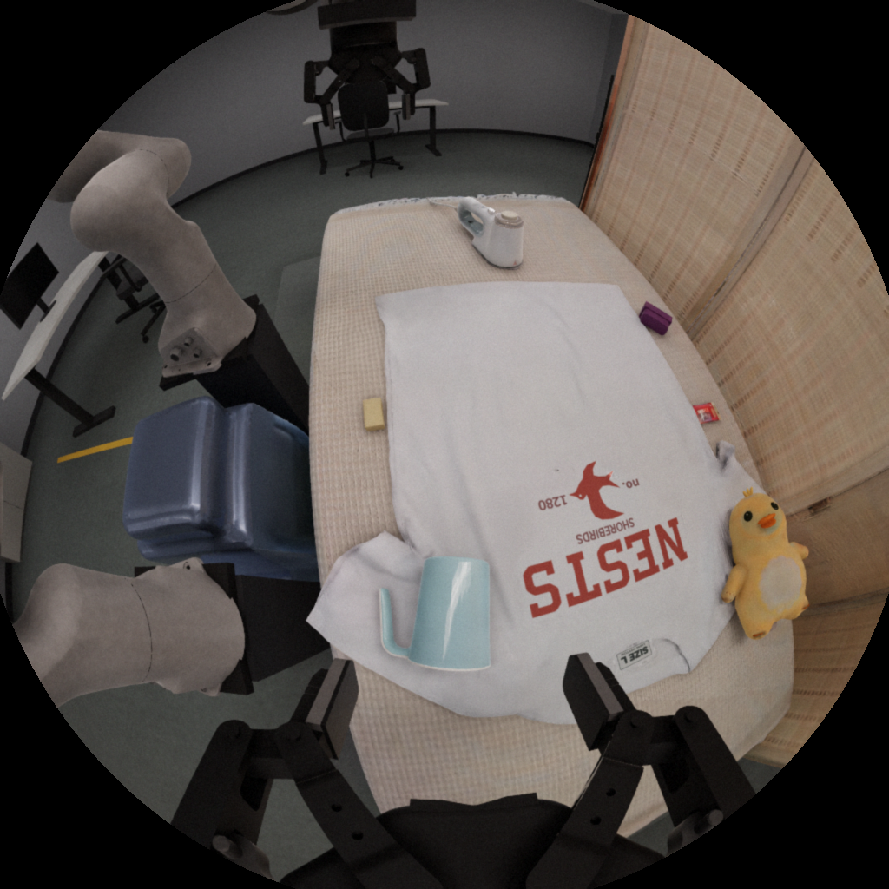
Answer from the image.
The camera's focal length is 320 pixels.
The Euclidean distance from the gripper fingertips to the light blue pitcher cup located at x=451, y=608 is 15.7 centimeters.
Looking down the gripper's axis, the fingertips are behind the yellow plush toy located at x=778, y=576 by 11.4 centimeters.
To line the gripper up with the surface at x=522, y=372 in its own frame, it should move 10.4 centimeters to the right and 17.5 centimeters up.
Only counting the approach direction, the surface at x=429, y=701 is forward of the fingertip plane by 15.4 centimeters.
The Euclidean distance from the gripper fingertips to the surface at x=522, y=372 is 40.4 centimeters.
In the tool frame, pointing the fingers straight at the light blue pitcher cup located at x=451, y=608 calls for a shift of 0.2 centimeters to the left and 6.0 centimeters down.
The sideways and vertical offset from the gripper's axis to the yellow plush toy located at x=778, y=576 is 42.1 centimeters to the right and 8.5 centimeters down.
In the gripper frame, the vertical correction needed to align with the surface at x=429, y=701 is 19.8 centimeters down.
